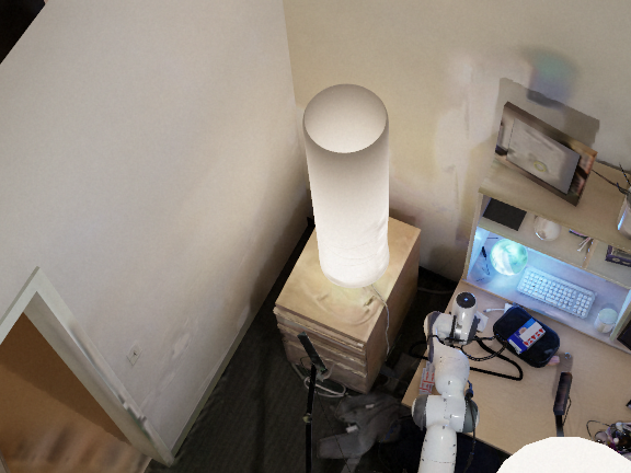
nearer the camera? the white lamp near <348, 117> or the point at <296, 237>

The white lamp near <348, 117>

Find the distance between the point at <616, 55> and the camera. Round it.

306 cm

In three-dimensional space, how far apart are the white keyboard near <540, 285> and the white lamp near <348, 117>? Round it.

117 cm

